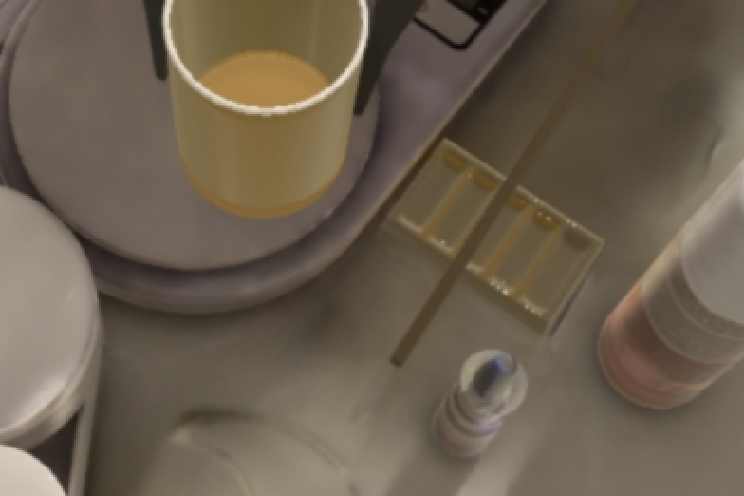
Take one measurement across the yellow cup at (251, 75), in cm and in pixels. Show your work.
Physical size ≈ 6.3 cm
Opposite edges: (168, 75), (358, 75)
Apparent size = 358 - 168 = 190 px
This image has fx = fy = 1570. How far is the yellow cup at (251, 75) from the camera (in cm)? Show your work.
Depth = focal length · physical size / apparent size = 1570 · 6.3 / 190 = 52.1 cm
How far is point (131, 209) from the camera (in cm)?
61.8
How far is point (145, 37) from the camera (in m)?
0.643
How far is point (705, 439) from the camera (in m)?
0.638
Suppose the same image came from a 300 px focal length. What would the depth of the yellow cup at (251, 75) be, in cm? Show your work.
Depth = focal length · physical size / apparent size = 300 · 6.3 / 190 = 9.9 cm
